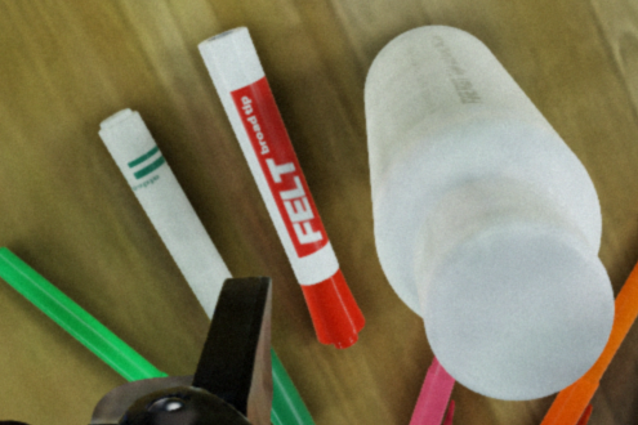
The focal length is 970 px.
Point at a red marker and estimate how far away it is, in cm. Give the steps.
Position in the image: (255, 130)
Edges: (220, 33), (325, 279)
Span in the image = √((325 − 220)² + (279 − 33)²) = 267 px
True span ≈ 9.3 cm
Distance = focal length × true span ÷ span in the image = 970 × 9.3 ÷ 267 = 33.8 cm
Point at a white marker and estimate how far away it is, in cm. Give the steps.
Position in the image: (132, 146)
Edges: (152, 223), (189, 200)
Span in the image = √((189 − 152)² + (223 − 200)²) = 44 px
True span ≈ 1.5 cm
Distance = focal length × true span ÷ span in the image = 970 × 1.5 ÷ 44 = 33.1 cm
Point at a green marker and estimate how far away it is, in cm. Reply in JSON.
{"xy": [103, 344], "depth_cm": 34.9}
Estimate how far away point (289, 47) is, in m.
0.340
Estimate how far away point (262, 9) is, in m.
0.337
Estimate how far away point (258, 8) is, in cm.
33.7
